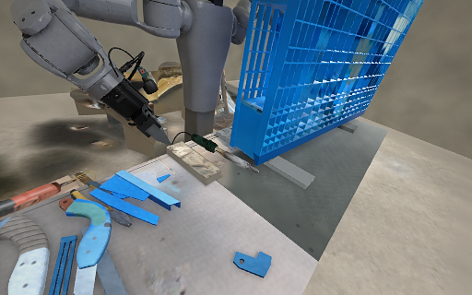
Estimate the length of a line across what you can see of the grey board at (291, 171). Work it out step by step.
Physical size ≈ 16.9 cm
Opposite edges: (269, 159), (310, 183)
Size in the image = √((310 − 269)² + (183 − 159)²) = 48 px
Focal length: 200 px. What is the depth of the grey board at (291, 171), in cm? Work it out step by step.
Depth = focal length × physical size / size in the image = 200 × 16.9 / 48 = 70.4 cm
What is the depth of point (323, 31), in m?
0.591
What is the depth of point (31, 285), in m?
0.327
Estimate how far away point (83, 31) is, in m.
0.327
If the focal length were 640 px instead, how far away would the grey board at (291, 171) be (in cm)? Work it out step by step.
Depth = focal length × physical size / size in the image = 640 × 16.9 / 48 = 225.3 cm
